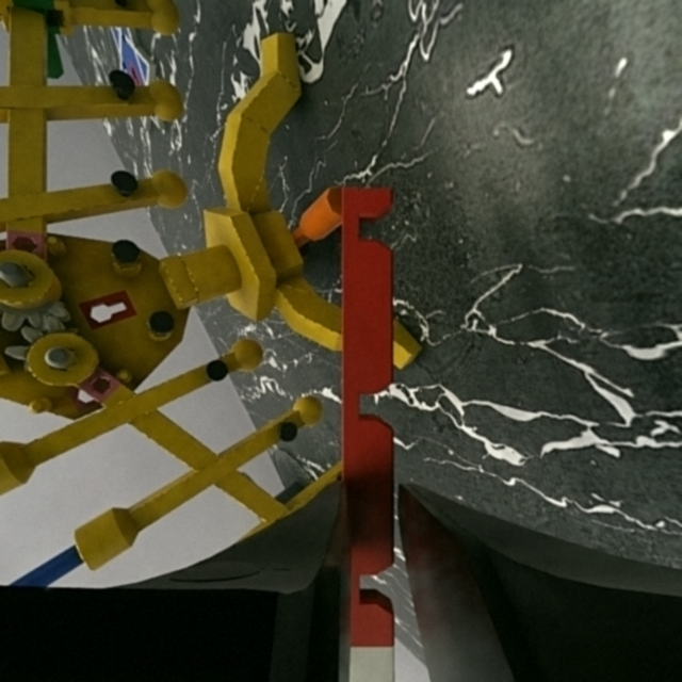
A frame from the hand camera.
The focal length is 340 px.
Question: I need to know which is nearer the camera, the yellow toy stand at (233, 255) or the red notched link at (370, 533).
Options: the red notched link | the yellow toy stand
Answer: the red notched link

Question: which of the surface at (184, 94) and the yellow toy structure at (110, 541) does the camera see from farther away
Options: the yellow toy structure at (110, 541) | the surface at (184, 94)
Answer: the surface at (184, 94)

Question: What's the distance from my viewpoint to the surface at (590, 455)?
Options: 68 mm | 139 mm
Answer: 139 mm

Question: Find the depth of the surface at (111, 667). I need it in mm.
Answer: 21 mm.

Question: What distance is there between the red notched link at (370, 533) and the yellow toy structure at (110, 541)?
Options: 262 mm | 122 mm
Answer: 122 mm

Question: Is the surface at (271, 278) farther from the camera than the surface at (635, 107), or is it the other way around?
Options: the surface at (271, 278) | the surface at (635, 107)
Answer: the surface at (271, 278)

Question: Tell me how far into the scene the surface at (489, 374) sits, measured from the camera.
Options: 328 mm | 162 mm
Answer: 162 mm

